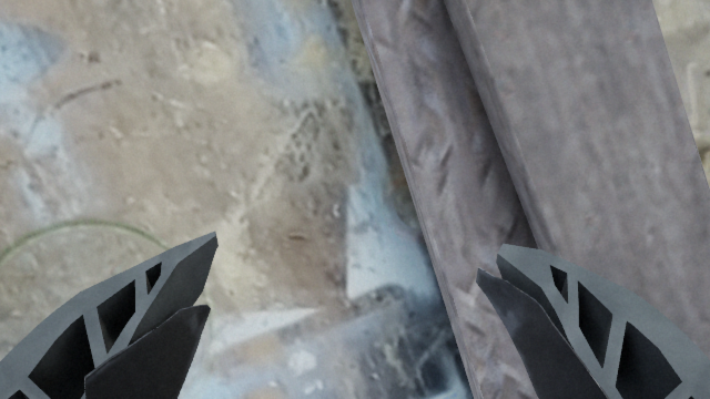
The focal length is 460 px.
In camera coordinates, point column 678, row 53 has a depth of 25 cm.
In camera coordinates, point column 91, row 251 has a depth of 23 cm.
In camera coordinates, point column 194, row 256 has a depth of 12 cm.
